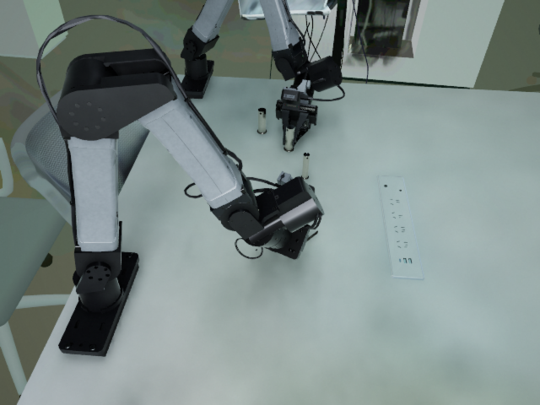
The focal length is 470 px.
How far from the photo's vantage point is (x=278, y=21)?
1096 mm

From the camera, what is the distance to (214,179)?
2.037 ft

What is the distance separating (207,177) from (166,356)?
301 millimetres

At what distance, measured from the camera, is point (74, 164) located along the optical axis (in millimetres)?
570

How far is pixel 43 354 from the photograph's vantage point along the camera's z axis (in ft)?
2.365

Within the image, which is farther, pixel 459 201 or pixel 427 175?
pixel 427 175

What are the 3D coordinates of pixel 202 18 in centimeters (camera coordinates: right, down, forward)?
(-17.4, -47.6, 120.9)

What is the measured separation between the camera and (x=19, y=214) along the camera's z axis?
1389mm

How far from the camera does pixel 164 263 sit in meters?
0.861

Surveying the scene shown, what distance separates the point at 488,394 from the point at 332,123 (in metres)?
0.748

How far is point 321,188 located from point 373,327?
35.8 centimetres

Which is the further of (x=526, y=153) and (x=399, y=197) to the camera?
(x=526, y=153)

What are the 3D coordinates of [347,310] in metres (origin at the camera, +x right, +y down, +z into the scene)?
(0.131, 0.182, 0.789)

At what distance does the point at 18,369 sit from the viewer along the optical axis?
137.0cm

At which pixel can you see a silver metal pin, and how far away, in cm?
[288,148], 112.3 cm

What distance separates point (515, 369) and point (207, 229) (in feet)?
1.903

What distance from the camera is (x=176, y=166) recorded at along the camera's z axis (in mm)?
1080

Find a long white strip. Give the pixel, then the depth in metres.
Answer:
(403, 259), 0.874 metres

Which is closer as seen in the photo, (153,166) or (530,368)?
(530,368)
